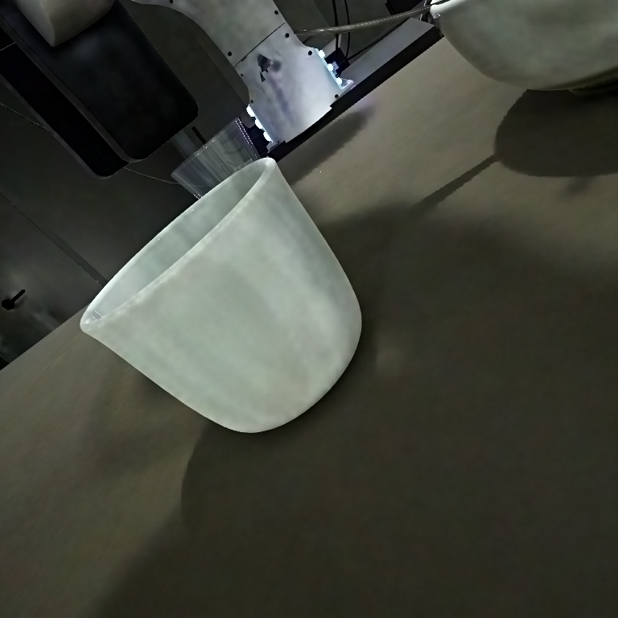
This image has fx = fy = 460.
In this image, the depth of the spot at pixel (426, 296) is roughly 0.18 m.
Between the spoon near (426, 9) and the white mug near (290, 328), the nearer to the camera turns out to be the white mug.
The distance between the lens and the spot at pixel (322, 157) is 0.48 m.
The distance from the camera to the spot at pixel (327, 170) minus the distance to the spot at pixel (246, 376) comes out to 0.27 m.
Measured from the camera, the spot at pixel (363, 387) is 0.16 m away.
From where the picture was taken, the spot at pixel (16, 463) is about 0.36 m away.
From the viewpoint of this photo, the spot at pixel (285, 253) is 0.14 m away.
